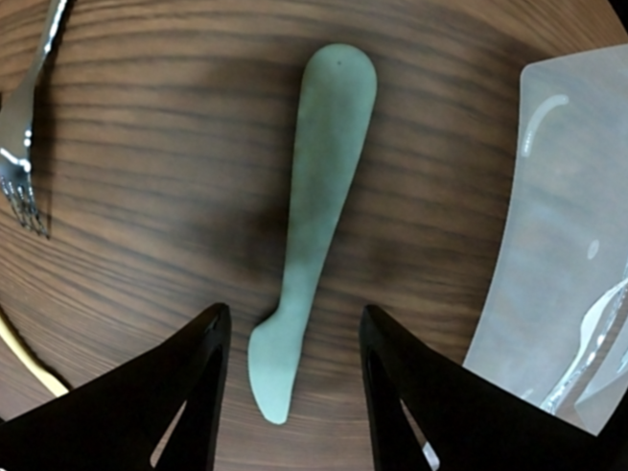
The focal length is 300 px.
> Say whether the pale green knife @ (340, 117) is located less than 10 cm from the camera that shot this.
Yes
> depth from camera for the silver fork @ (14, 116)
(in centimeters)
6 cm
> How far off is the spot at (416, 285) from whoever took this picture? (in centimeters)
11 cm
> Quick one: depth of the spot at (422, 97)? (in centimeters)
9 cm
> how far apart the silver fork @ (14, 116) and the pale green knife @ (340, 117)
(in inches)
5 in
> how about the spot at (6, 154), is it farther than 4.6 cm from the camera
Yes
